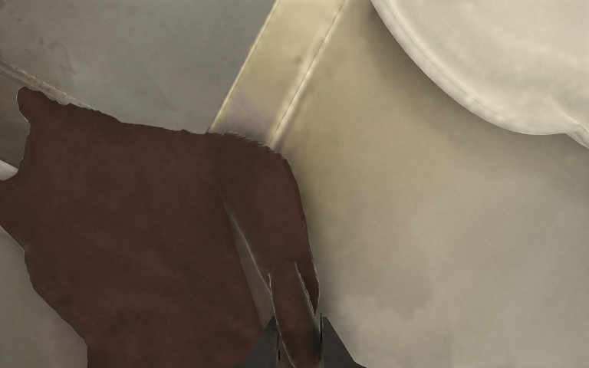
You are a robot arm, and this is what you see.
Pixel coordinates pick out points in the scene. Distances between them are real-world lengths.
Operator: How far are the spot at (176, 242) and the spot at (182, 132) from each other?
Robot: My estimate is 1.6 inches.
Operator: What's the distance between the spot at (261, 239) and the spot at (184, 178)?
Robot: ~1.8 inches
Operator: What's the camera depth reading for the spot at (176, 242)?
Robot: Looks like 7.0 inches.
